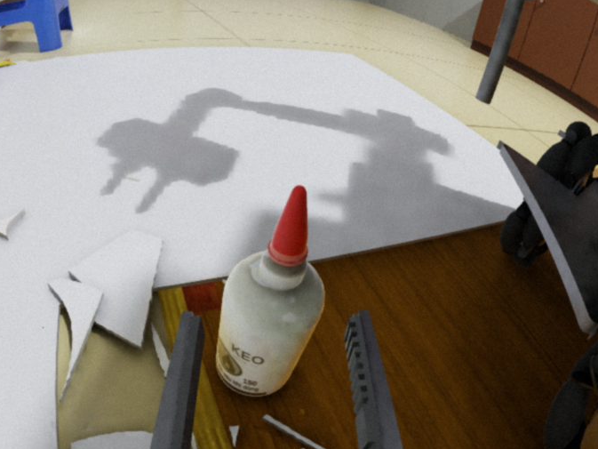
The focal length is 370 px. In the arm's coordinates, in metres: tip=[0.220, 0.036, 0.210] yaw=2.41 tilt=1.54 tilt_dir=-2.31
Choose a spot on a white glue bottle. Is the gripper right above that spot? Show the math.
White glue bottle: pixel (246, 331)
Where the gripper would land: (248, 433)
Error right in the picture: about -0.009 m
Error up in the picture: about 0.026 m
Picture right, in the arm's axes = (cos(yaw), sin(yaw)) = (cos(2.41), sin(2.41)) = (-0.744, 0.668)
Picture up, in the arm's axes = (-sin(yaw), cos(yaw)) = (-0.668, -0.744)
Move = error right * picture right + error up * picture up = -0.009 * (-0.744, 0.668) + 0.026 * (-0.668, -0.744) = (-0.011, -0.025) m
New position = tip + move = (0.220, 0.036) + (-0.011, -0.025) = (0.209, 0.011) m
Length of the move = sqrt((-0.011)^2 + (-0.025)^2) = 0.027 m
Lined up (within 0.02 m)? 0.027 >= 0.02, so no
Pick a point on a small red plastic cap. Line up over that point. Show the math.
Small red plastic cap: pixel (290, 226)
Where the gripper would land: (248, 433)
Error right in the picture: about 0.004 m
Error up in the picture: about 0.042 m
Picture right, in the arm's axes = (cos(yaw), sin(yaw)) = (cos(2.41), sin(2.41)) = (-0.744, 0.668)
Picture up, in the arm's axes = (-sin(yaw), cos(yaw)) = (-0.668, -0.744)
Move = error right * picture right + error up * picture up = 0.004 * (-0.744, 0.668) + 0.042 * (-0.668, -0.744) = (-0.031, -0.029) m
New position = tip + move = (0.220, 0.036) + (-0.031, -0.029) = (0.189, 0.007) m
Length of the move = sqrt((-0.031)^2 + (-0.029)^2) = 0.042 m
Lined up before the move (within 0.02 m)? 0.042 >= 0.02, so no
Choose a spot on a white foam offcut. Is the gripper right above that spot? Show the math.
White foam offcut: pixel (123, 315)
Where the gripper would land: (248, 433)
Error right in the picture: about -0.095 m
Error up in the picture: about 0.075 m
Picture right, in the arm's axes = (cos(yaw), sin(yaw)) = (cos(2.41), sin(2.41)) = (-0.744, 0.668)
Picture up, in the arm's axes = (-sin(yaw), cos(yaw)) = (-0.668, -0.744)
Move = error right * picture right + error up * picture up = -0.095 * (-0.744, 0.668) + 0.075 * (-0.668, -0.744) = (0.021, -0.119) m
New position = tip + move = (0.220, 0.036) + (0.021, -0.119) = (0.241, -0.083) m
Length of the move = sqrt(0.021^2 + (-0.119)^2) = 0.121 m
Lined up (within 0.02 m)? 0.121 >= 0.02, so no
